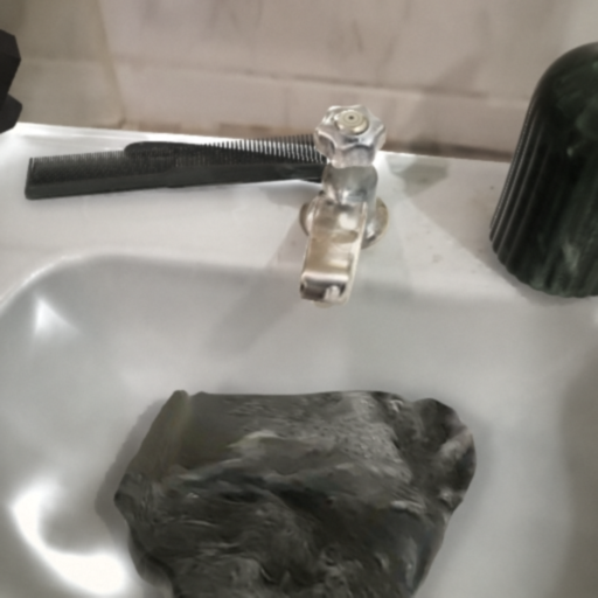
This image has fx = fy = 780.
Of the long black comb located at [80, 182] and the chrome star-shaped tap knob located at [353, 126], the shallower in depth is the chrome star-shaped tap knob.
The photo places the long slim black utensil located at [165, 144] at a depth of 18 inches.
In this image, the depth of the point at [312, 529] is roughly 16 inches.
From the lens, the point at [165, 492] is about 17 inches away.
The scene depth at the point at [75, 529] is 17 inches.
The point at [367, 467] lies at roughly 17 inches from the camera.
